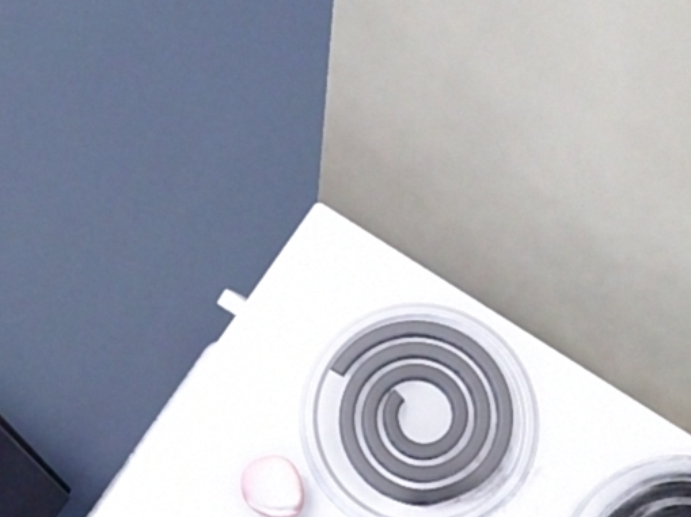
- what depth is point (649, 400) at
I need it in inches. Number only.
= 29.2
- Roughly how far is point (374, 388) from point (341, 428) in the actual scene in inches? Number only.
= 1.1
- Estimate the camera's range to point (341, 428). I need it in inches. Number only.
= 28.8
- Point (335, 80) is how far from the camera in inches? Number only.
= 24.7
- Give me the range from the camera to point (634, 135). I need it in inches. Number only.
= 20.1
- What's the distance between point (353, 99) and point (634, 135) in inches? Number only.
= 6.4
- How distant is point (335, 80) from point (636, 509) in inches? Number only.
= 11.0
